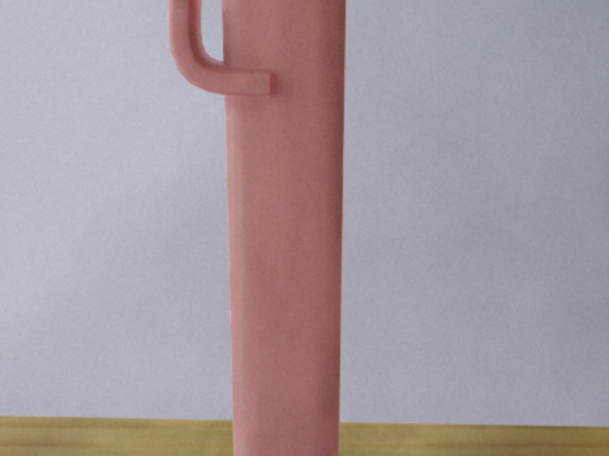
Question: Is the camera more than 30 centimetres away from the surface at (175,455)?
Answer: no

Question: distance from camera to the surface at (258,60) (centimeters)? Say it as you would aloud.
Answer: eleven centimetres

Question: the depth at the surface at (240,50) (centimeters)? Say it as you would aloud.
Answer: eleven centimetres

